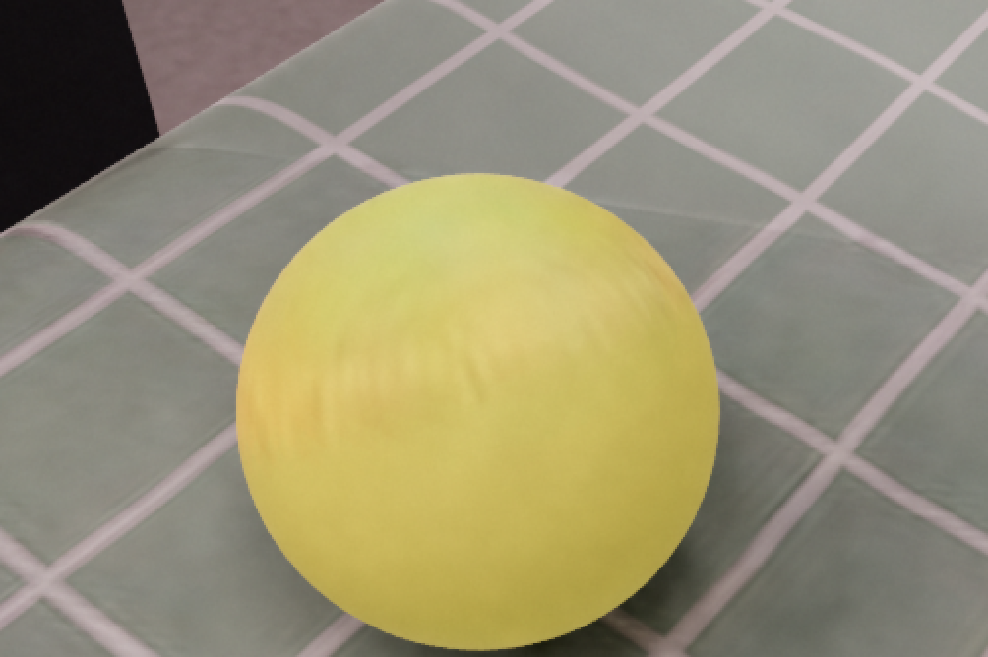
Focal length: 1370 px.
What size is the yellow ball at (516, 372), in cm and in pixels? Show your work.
Physical size ≈ 5.9 cm
Endpoints: (307, 581), (647, 242)
Apparent size = sqrt((647 - 307)^2 + (581 - 242)^2) = 480 px
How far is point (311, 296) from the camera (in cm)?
16.1
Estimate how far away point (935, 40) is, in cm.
29.8
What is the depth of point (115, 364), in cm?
22.5
